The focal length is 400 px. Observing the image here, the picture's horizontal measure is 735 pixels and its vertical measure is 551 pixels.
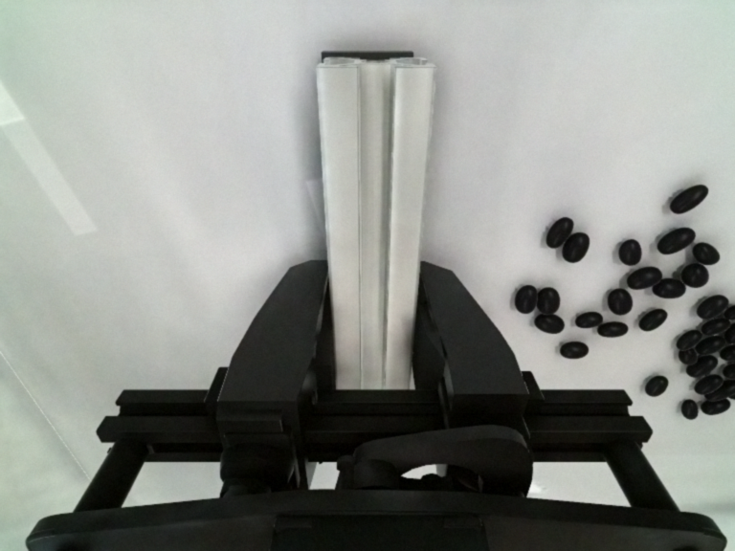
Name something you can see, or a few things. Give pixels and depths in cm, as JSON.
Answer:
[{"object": "silver aluminium profile bar", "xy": [367, 301], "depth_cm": 9.8}, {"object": "black bean", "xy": [716, 301], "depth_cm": 11.7}]

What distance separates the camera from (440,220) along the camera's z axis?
0.351 feet

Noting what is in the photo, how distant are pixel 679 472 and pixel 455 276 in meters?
0.155

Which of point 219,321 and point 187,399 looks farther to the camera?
point 219,321

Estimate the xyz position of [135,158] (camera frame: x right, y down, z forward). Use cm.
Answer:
(-5.7, -2.9, 9.8)

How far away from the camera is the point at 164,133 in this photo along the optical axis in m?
0.095

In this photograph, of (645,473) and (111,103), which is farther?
(111,103)

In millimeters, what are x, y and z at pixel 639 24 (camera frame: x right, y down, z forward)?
(56, -52, 83)

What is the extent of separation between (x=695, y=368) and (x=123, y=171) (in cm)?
18.0

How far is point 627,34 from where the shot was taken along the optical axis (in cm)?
8.4

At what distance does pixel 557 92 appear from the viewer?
0.090 metres

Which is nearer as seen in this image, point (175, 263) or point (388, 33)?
point (388, 33)

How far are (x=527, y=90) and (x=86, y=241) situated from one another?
0.119 metres

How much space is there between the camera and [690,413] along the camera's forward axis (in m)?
0.144

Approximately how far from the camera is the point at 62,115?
3.64 inches

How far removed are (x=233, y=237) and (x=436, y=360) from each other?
2.56 inches

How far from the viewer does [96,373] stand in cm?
13.8

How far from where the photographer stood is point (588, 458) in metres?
0.076
